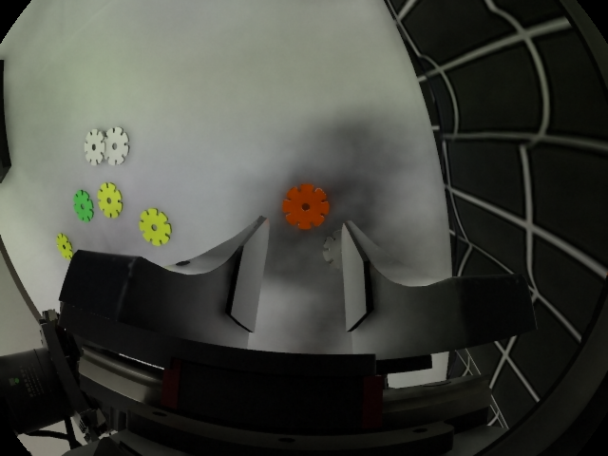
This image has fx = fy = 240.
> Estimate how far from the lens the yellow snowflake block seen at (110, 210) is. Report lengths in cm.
16.6 cm.
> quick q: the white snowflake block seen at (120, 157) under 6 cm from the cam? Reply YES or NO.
NO.
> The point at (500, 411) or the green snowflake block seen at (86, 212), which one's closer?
The point at (500, 411).
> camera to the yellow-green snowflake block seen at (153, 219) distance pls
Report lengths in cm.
17.0 cm.
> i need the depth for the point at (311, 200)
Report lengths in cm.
16.6 cm.
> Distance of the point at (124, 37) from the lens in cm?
11.8 cm.
